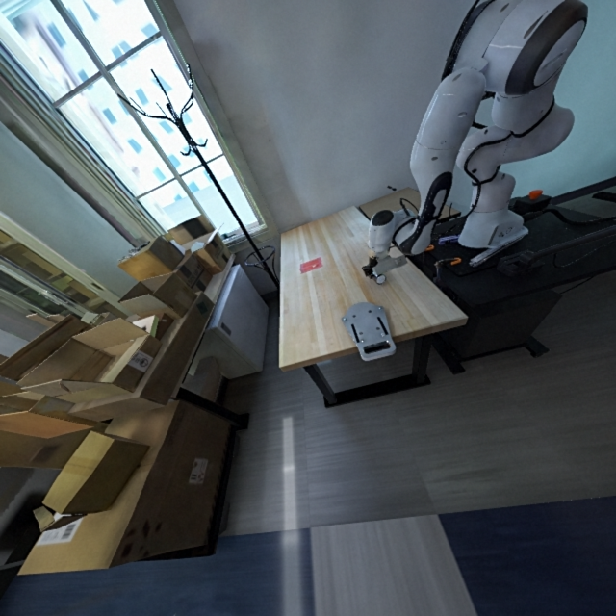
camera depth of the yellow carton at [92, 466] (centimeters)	71.3
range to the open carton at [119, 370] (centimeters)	78.2
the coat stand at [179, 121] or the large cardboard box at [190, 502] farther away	coat stand
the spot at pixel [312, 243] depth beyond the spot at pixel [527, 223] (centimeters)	66.5
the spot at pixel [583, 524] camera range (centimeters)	72.2
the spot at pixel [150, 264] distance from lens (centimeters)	133.6
